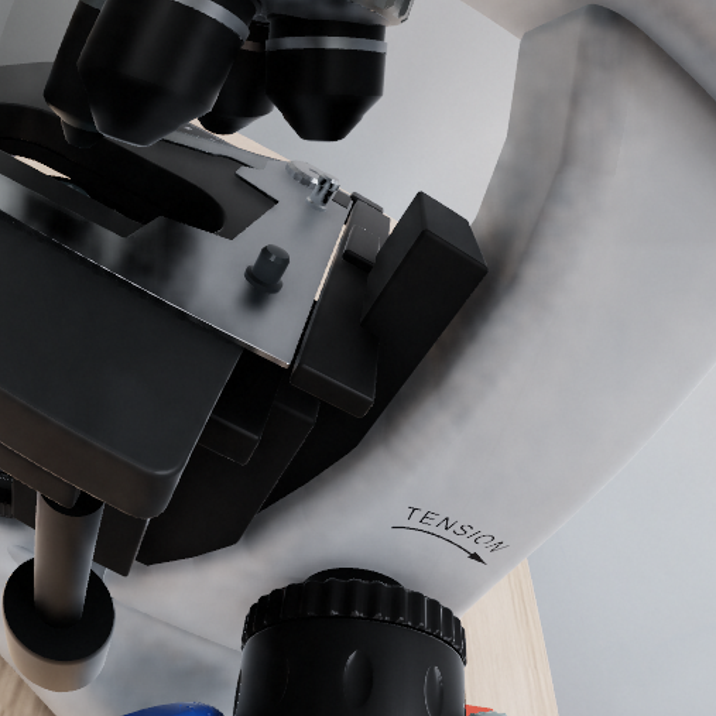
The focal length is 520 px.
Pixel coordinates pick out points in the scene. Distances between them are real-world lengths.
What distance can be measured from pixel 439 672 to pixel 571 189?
9.4cm

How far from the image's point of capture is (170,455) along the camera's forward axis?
58 mm

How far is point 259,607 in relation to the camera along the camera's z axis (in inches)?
4.17

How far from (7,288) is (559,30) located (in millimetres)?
100

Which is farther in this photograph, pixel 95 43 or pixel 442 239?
pixel 442 239

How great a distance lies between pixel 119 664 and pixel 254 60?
0.612ft

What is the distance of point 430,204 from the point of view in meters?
0.113

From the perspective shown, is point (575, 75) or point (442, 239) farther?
point (442, 239)

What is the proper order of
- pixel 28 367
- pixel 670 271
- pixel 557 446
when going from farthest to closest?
1. pixel 557 446
2. pixel 670 271
3. pixel 28 367

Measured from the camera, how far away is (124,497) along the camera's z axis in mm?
57

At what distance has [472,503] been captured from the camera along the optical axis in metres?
0.106

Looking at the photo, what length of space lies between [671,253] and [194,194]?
11.0cm

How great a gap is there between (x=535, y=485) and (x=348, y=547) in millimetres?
46

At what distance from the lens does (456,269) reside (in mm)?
94

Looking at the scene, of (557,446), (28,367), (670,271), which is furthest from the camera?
(557,446)

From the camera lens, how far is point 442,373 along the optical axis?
101 millimetres

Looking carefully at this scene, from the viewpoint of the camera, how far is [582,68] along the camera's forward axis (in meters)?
0.066

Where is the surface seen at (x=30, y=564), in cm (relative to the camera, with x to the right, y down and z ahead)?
(-7.0, 4.2, 8.8)

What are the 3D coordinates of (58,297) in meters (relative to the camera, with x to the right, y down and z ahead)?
(-0.044, -0.009, 0.067)

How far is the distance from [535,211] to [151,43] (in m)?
0.068

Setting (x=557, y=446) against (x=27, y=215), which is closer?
(x=27, y=215)

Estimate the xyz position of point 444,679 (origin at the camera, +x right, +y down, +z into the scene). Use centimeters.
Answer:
(1.6, 6.6, 9.0)

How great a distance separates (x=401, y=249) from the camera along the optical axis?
0.332 ft
